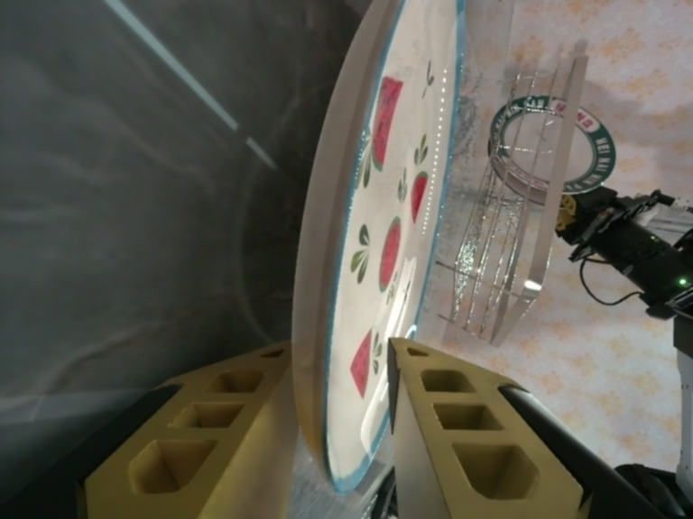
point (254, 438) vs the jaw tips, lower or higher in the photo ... lower
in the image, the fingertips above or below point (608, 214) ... below
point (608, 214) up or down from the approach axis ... down
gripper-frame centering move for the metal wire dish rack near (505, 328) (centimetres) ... right 22.9, down 22.8
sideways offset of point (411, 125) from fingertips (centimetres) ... right 3.0
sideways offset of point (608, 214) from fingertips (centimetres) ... right 32.3
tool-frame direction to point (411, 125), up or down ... up
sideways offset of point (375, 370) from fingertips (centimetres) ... right 1.6
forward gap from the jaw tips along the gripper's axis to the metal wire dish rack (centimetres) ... 27.1
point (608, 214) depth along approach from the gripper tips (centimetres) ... 29.3
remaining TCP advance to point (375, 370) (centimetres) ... 4.8
